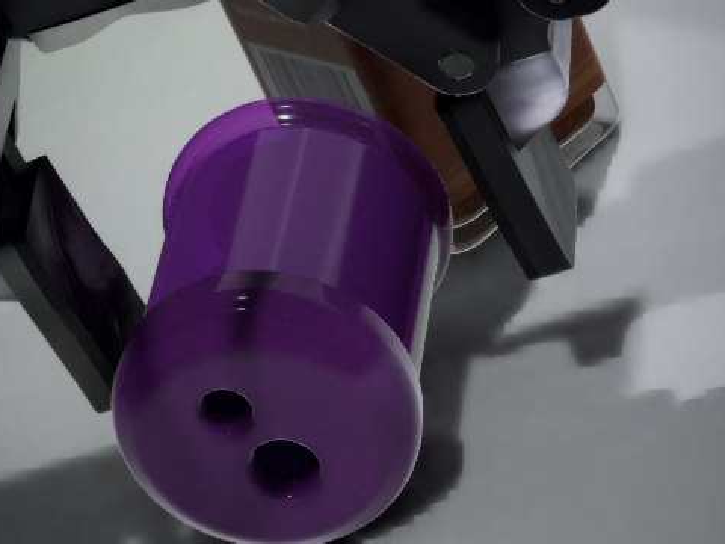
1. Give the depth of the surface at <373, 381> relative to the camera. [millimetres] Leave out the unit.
486
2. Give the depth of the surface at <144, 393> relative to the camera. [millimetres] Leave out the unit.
490
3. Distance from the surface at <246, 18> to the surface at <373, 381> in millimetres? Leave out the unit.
94
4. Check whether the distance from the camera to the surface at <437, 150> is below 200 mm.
nope
